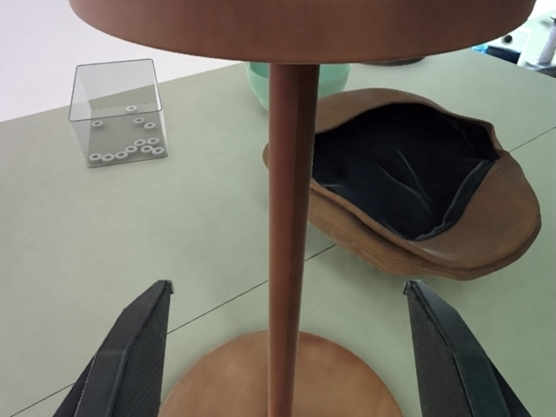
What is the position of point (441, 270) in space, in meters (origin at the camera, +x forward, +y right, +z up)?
(0.266, 0.101, -0.038)

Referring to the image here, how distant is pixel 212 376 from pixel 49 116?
43.3cm

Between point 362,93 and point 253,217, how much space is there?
161 millimetres

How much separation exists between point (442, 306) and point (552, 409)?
0.235m

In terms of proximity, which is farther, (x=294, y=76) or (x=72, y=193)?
(x=72, y=193)

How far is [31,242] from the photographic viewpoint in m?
0.372

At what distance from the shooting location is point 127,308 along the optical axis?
0.330 ft

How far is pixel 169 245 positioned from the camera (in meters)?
0.372

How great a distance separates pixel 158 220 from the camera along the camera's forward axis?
0.397 m

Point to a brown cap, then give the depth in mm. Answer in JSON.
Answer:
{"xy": [401, 212], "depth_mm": 397}

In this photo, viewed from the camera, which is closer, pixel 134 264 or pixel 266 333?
pixel 266 333

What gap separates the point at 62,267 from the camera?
0.351 meters

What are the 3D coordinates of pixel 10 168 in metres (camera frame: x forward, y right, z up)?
(0.458, -0.284, 0.043)

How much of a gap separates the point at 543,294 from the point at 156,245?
317 millimetres

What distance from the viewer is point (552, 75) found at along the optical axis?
1662 mm

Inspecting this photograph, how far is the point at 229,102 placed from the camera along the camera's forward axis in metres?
0.581

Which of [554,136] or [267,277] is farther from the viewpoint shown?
[554,136]

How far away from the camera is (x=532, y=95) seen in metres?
0.610

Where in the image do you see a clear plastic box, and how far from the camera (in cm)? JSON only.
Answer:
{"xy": [118, 88], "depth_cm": 55.2}
